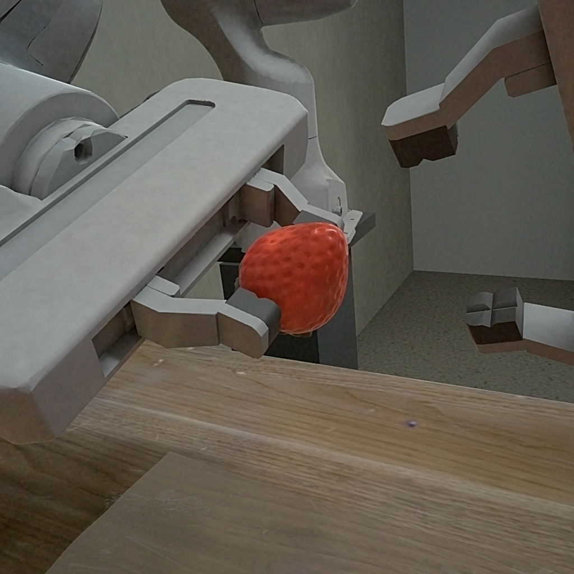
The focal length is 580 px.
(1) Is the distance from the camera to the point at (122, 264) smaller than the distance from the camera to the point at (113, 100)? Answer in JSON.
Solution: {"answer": true}
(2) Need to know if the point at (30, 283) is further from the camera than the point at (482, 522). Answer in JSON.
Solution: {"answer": false}
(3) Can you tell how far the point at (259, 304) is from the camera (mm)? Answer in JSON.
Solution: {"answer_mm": 206}
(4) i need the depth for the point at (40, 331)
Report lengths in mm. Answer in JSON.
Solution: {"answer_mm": 183}
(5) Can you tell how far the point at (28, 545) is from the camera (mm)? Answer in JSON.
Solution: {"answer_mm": 332}
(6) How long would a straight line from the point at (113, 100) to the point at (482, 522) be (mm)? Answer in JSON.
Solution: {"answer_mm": 1106}
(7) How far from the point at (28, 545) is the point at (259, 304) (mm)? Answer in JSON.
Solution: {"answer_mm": 235}
